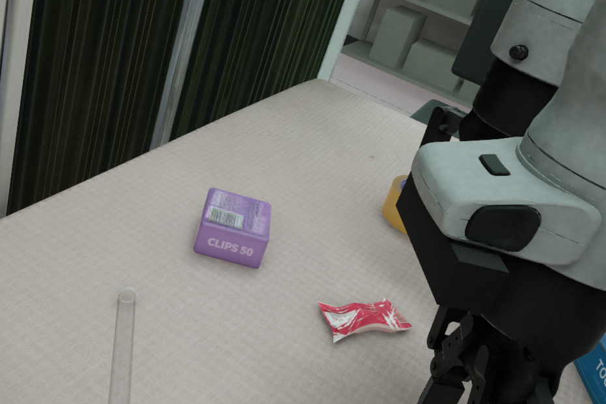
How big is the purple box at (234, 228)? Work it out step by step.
True size ≈ 6.7 cm
Edges: (200, 219), (269, 237)
Size in the image = sqrt((269 - 200)^2 + (237 - 219)^2) = 71 px
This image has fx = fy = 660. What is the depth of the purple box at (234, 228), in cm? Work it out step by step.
Depth = focal length * true size / size in the image = 660 * 6.7 / 71 = 62.3 cm
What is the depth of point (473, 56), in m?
2.185
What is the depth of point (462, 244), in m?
0.305
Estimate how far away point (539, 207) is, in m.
0.293
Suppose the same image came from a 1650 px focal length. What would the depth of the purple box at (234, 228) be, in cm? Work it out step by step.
Depth = focal length * true size / size in the image = 1650 * 6.7 / 71 = 155.7 cm
